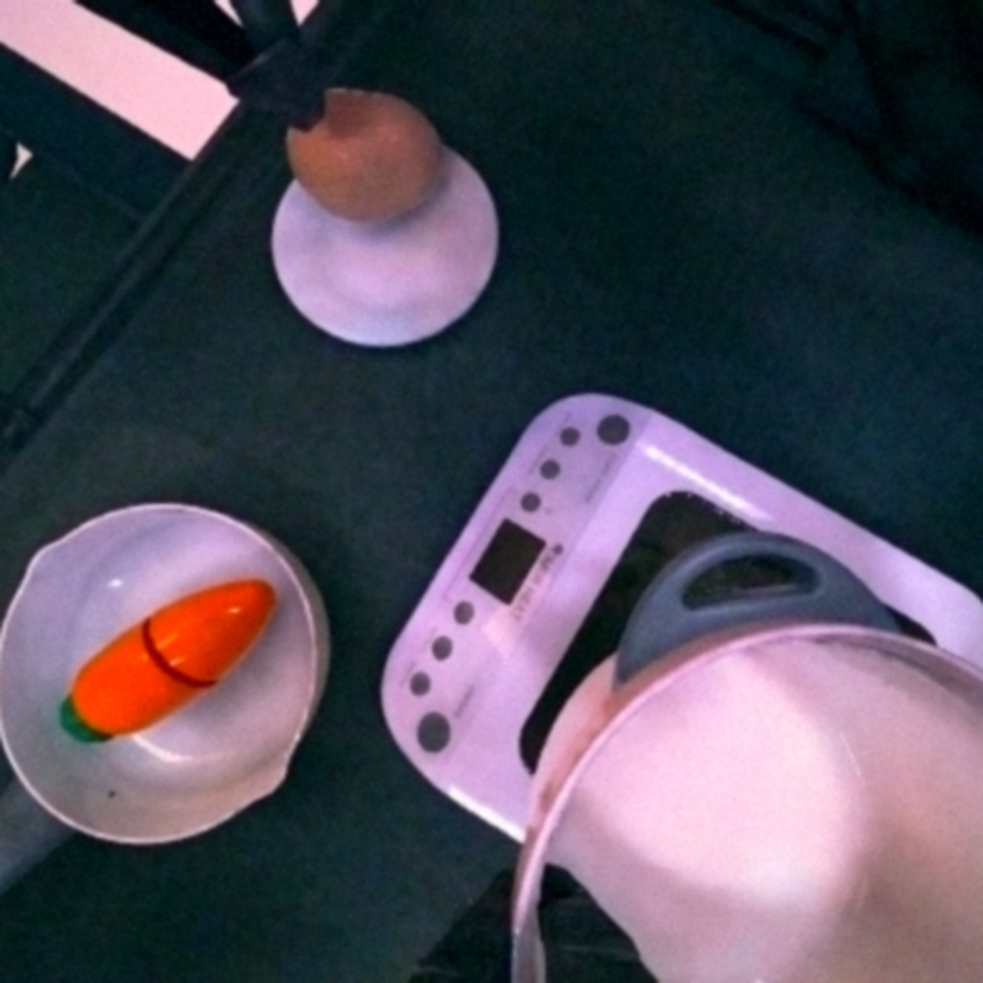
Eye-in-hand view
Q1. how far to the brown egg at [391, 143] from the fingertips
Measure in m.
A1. ~0.233 m

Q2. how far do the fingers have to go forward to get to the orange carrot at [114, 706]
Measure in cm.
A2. ~6.0 cm

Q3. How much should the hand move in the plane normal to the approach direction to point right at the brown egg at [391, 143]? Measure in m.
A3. 0.054 m to the left / 0.207 m up

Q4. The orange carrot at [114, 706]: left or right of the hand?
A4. left

